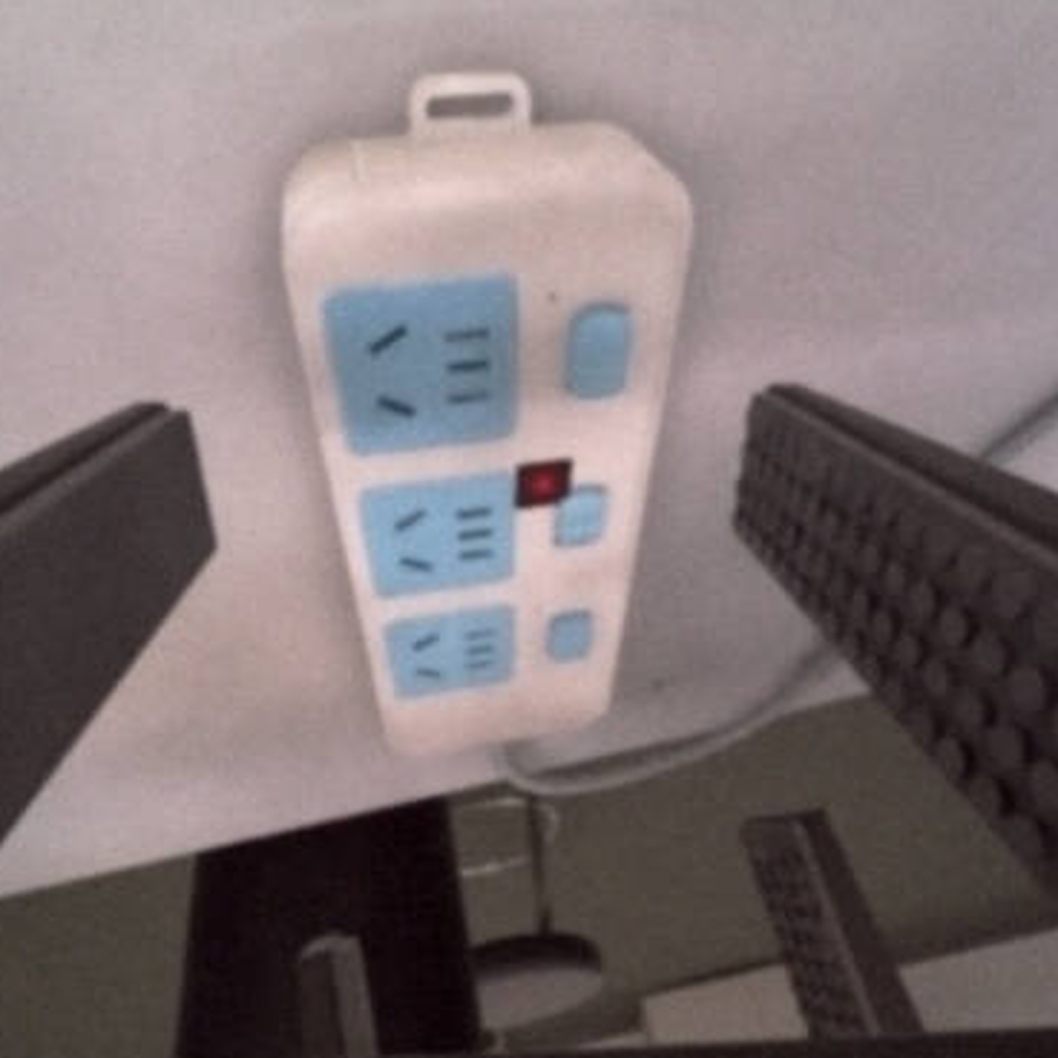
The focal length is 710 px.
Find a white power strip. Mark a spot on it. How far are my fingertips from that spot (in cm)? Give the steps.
Where the fingertips would meet: at (471, 445), depth ≈ 10.9 cm
White power strip: at (478, 421), depth ≈ 14.0 cm
Ahead = object depth - fingertip depth = 14.0 - 10.9 = 3.1 cm
Right of the fingertips ≈ 0.1 cm
Down from the fingertips ≈ -1.1 cm
Distance = sqrt(ahead^2 + right^2 + down^2) = sqrt(3.1^2 + 0.1^2 + (-1.1)^2) = 3.3 cm
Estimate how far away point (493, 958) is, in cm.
111.9
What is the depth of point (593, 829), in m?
1.881
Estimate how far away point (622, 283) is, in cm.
12.6
